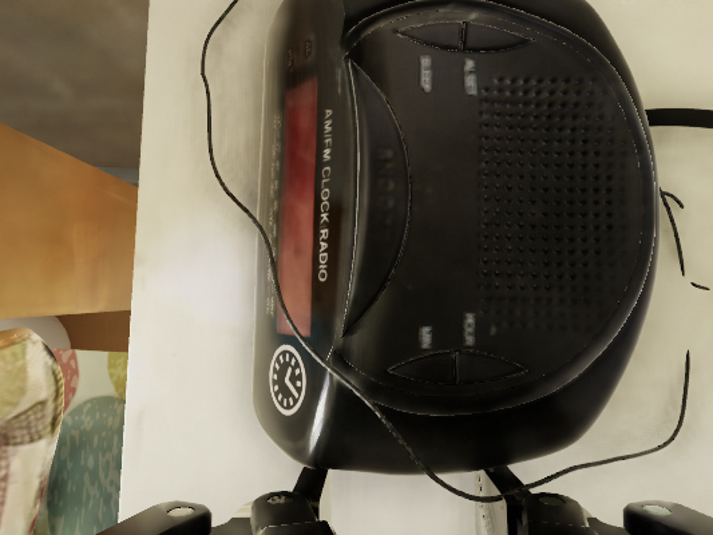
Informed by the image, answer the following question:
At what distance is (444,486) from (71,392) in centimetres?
38.2

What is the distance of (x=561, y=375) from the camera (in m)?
0.12

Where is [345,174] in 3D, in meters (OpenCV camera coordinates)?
(-0.003, -0.022, 0.130)

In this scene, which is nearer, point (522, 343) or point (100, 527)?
point (522, 343)

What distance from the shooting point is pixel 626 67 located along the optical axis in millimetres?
135

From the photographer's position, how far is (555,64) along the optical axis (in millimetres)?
126

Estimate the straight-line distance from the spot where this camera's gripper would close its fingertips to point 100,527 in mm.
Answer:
311

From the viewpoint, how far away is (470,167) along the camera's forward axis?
0.12m

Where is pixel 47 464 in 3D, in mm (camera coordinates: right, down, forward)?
(-155, 99, 273)

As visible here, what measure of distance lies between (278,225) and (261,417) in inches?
2.17

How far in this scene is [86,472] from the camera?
1.249ft

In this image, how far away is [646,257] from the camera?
125 millimetres

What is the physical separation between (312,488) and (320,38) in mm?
112

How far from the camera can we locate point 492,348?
123 millimetres

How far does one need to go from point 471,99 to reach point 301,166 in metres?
0.05

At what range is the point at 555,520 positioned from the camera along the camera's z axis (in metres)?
0.10

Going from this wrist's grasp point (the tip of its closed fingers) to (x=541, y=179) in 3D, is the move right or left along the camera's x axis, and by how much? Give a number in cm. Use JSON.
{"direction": "right", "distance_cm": 2.9}

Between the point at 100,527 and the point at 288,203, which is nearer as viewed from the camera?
the point at 288,203

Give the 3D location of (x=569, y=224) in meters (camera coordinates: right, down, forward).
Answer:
(0.050, -0.010, 0.124)

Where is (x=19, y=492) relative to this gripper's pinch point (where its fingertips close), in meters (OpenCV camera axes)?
(-0.177, 0.045, 0.108)

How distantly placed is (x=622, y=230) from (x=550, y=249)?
1.8cm

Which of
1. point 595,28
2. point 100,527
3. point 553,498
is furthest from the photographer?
point 100,527

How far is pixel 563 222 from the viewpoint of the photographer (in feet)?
0.41

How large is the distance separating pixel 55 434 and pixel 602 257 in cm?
27.2

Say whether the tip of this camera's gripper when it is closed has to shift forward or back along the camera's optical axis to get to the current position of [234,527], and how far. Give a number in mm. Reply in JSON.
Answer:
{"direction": "back", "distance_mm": 44}

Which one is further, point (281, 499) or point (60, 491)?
point (60, 491)

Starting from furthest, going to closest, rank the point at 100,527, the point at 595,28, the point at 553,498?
the point at 100,527 → the point at 595,28 → the point at 553,498
